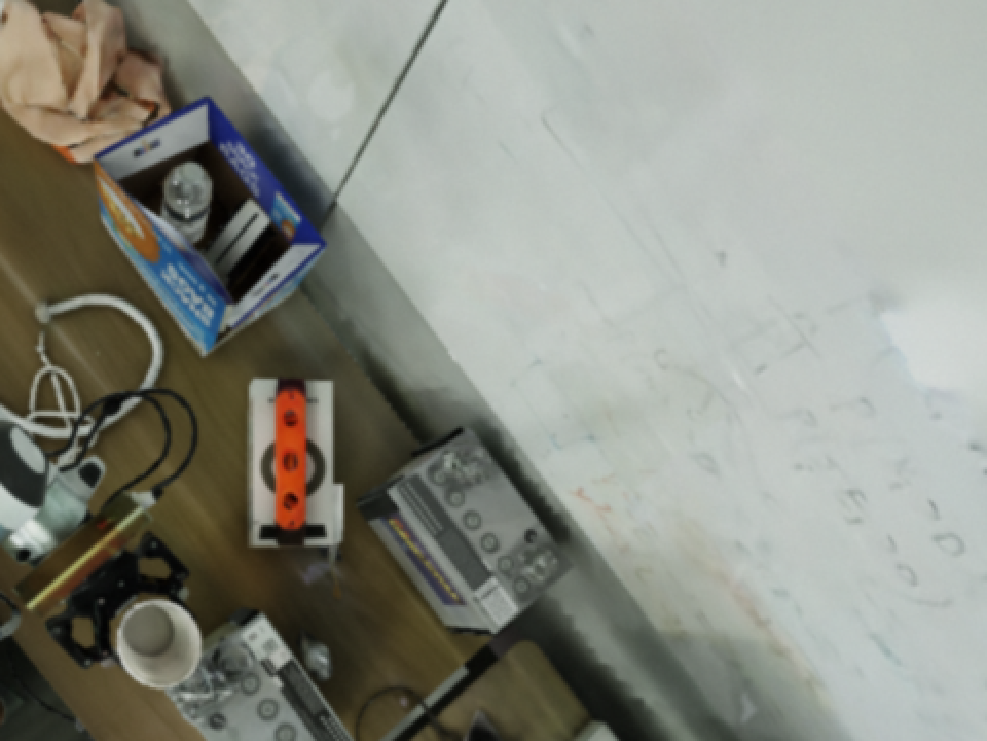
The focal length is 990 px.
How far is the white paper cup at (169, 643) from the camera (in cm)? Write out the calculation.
True size ≈ 9.1 cm
Edge pixels: (117, 643), (201, 643)
Size in the image = 201 - 117 = 84 px
Distance from the camera = focal length × true size / size in the image = 990 × 9.1 / 84 = 107.2 cm
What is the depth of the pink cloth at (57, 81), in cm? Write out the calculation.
True size ≈ 20.3 cm
Edge pixels: (15, 119), (125, 23)
Size in the image = √((125 - 15)² + (119 - 23)²) = 146 px
Distance from the camera = focal length × true size / size in the image = 990 × 20.3 / 146 = 137.7 cm
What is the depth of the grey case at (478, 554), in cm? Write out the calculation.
True size ≈ 24.3 cm
Edge pixels: (409, 463), (521, 611)
Size in the image = √((521 - 409)² + (611 - 463)²) = 186 px
Distance from the camera = focal length × true size / size in the image = 990 × 24.3 / 186 = 129.3 cm
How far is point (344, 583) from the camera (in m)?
1.416
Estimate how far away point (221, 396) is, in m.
1.408
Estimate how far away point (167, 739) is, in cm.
132.8
